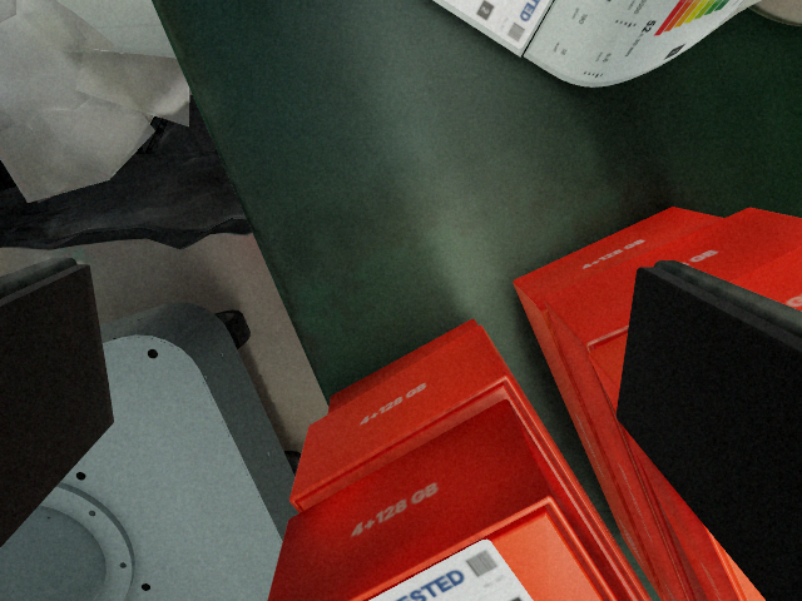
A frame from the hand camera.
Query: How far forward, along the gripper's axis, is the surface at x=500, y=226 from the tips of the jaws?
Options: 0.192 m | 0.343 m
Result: 0.192 m
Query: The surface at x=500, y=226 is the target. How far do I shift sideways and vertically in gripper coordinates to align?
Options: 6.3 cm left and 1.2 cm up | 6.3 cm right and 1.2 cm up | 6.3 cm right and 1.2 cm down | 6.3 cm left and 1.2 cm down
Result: 6.3 cm right and 1.2 cm down
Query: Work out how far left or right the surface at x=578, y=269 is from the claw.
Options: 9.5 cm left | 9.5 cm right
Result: 9.5 cm right
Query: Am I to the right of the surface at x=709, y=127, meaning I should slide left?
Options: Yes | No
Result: No
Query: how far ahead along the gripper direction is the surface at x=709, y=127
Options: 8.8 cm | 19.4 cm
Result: 19.4 cm
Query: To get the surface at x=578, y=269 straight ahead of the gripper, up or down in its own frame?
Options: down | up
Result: down
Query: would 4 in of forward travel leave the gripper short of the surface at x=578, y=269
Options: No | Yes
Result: Yes
